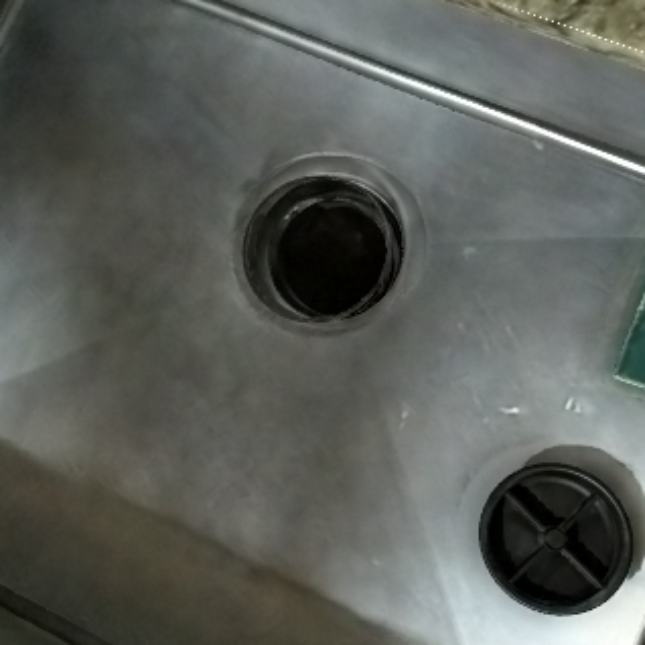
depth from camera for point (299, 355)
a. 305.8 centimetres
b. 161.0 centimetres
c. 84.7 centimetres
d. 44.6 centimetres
c.

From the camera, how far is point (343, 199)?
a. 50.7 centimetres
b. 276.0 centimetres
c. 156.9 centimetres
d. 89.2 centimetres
d.

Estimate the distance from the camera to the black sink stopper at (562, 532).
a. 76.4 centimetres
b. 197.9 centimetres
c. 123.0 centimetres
a.

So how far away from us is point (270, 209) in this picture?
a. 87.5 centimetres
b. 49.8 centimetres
a.

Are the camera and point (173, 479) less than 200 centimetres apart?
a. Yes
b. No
a.

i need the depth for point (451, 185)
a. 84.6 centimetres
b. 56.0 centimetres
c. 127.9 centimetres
a.

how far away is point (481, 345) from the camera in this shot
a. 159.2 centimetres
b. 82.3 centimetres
b.

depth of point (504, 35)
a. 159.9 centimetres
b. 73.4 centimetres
b.

